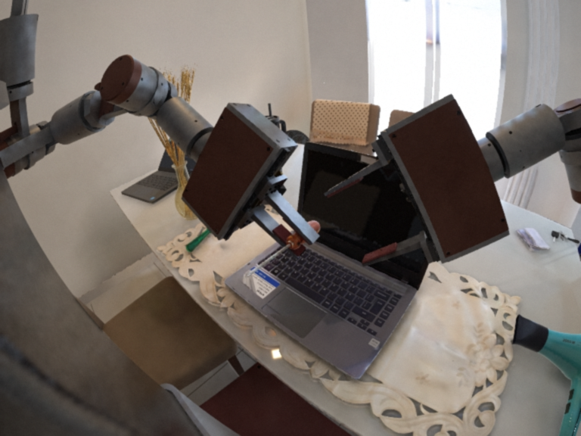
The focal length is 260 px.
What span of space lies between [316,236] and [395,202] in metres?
0.257

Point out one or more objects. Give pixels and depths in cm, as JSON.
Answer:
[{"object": "cream cloth", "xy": [448, 336], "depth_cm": 38.3}, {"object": "orange handled screwdriver", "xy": [291, 240], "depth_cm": 28.3}]

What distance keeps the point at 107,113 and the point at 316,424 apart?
0.916 m

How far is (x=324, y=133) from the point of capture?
1.463 metres

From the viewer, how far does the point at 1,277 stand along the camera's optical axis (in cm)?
5.3

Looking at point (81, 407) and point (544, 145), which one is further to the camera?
point (544, 145)

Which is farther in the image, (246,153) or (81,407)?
(246,153)

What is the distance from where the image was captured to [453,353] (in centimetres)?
35.1

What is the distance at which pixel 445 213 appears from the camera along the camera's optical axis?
22.5 centimetres

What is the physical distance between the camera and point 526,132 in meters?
0.163

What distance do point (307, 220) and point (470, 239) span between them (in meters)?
0.447

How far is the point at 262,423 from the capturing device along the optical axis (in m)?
0.627

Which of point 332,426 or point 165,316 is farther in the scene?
point 165,316

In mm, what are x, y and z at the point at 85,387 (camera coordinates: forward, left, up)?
(75, 94, -77)

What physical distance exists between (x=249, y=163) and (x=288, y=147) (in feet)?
0.147

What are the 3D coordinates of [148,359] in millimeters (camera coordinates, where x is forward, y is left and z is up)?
(654, 449, -449)

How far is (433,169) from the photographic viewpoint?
8.61 inches

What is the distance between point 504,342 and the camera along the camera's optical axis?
33.4 cm
